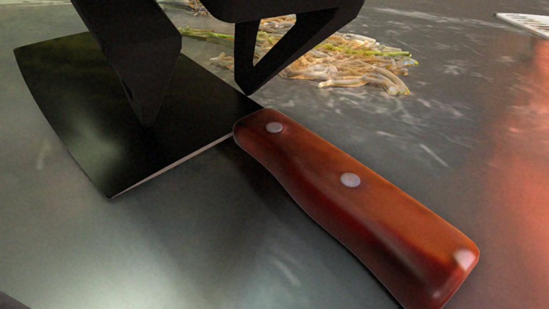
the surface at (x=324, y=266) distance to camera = 110mm.
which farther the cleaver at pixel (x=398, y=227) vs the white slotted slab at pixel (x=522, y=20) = The white slotted slab.
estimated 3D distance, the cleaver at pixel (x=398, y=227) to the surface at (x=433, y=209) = 43mm.
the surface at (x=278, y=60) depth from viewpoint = 157mm.
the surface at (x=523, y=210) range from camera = 141mm.
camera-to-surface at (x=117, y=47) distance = 81mm.
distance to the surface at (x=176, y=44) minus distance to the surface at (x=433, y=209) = -46mm.
